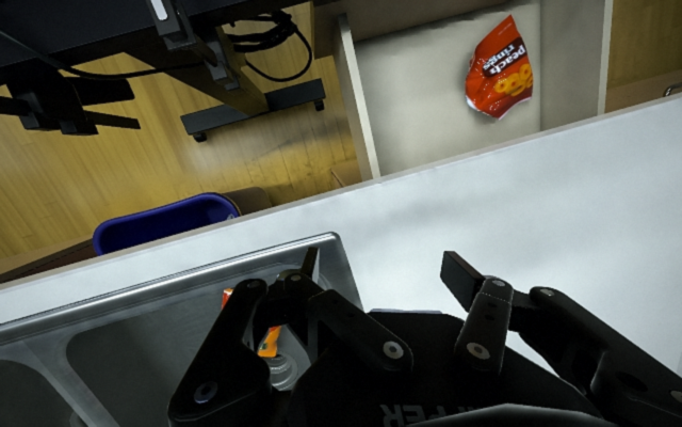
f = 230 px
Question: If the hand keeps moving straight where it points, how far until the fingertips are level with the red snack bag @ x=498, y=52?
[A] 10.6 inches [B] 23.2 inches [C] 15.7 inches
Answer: A

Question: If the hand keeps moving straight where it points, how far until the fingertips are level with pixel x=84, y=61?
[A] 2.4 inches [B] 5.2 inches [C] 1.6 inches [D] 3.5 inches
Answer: D

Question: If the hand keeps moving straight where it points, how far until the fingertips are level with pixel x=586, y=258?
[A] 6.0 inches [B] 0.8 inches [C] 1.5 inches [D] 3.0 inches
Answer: A

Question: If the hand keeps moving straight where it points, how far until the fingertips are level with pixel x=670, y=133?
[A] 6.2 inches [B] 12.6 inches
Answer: A

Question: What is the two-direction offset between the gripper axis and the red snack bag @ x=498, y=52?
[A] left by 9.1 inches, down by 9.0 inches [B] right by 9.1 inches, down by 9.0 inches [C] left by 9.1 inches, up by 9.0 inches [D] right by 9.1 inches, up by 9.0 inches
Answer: D

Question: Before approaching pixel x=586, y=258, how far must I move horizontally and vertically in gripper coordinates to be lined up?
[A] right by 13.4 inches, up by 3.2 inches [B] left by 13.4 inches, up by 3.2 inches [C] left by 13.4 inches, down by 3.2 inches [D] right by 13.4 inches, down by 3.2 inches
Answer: D

